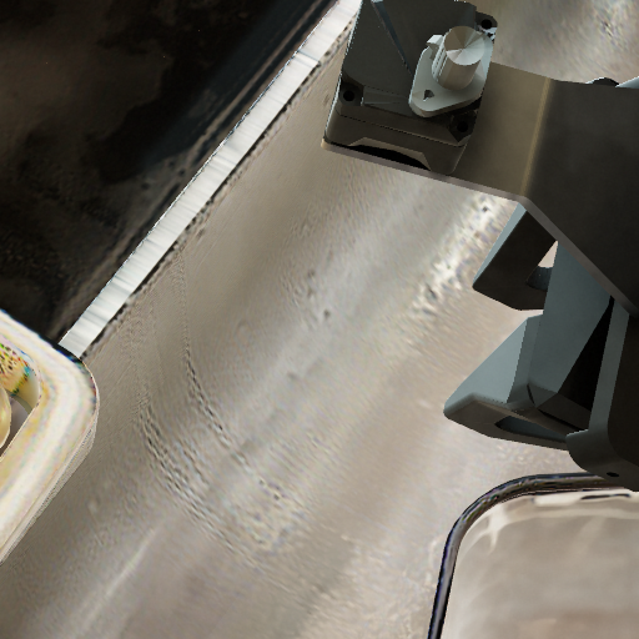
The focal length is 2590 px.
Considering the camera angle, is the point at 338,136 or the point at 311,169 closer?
the point at 338,136

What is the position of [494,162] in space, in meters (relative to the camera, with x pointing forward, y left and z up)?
(0.480, -0.033, 0.029)

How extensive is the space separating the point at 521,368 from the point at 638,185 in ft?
0.149

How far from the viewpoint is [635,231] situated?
492 mm

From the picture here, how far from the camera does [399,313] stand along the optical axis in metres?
0.849

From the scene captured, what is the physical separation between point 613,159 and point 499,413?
8.8cm

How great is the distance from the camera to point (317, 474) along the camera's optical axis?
821 millimetres

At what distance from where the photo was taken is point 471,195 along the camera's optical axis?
2.858 ft

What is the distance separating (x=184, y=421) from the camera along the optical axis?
2.587 ft

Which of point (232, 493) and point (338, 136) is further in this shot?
point (232, 493)

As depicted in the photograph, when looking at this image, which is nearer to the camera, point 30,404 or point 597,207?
point 597,207

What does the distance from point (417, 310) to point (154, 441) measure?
0.383 feet

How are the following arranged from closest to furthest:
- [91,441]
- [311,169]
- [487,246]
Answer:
[91,441] → [311,169] → [487,246]

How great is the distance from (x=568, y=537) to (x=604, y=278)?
0.761 ft

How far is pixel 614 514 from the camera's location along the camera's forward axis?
0.700 m

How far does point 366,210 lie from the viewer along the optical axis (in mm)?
840

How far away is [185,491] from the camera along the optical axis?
794 millimetres

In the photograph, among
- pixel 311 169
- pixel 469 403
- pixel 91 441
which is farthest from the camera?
pixel 311 169

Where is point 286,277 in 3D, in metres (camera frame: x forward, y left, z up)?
(0.814, 0.010, 0.013)

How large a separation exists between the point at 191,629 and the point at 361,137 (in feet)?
1.135

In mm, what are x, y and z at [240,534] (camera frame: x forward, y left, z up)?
(804, 25, -67)

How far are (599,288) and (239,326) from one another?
0.301 m

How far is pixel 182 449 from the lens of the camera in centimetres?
79.1
